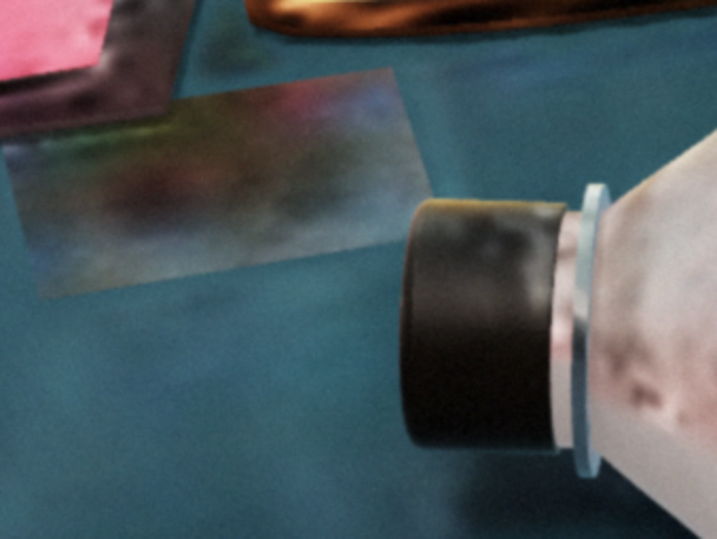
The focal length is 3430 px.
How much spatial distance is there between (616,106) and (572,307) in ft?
0.295

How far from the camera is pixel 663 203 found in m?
0.372

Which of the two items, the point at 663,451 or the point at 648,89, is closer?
the point at 663,451

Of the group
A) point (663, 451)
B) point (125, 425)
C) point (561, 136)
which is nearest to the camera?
point (663, 451)

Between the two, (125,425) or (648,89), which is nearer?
(125,425)

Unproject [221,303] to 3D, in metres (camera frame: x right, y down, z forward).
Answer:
(-0.018, 0.004, 0.439)

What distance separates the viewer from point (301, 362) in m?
0.430

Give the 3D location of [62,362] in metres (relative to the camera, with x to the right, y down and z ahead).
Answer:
(-0.038, 0.012, 0.434)

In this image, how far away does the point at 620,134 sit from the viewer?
1.491ft

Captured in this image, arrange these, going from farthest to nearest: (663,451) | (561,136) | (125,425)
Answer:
(561,136) → (125,425) → (663,451)

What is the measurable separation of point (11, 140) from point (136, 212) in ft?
0.078

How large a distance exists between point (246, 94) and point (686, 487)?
0.119 m

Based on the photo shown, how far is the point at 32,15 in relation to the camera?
1.567ft

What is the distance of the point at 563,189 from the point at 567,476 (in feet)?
0.164

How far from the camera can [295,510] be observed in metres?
0.413

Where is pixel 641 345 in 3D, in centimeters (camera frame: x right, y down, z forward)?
(3.0, 0.8, 36.7)

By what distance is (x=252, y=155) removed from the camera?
0.458 metres

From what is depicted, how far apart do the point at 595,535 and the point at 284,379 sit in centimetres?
4.7

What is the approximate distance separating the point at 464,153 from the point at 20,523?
0.082 meters

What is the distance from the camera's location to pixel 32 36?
1.557 feet

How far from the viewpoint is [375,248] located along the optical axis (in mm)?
443

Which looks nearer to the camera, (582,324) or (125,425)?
(582,324)

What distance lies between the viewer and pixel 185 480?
41.8 cm
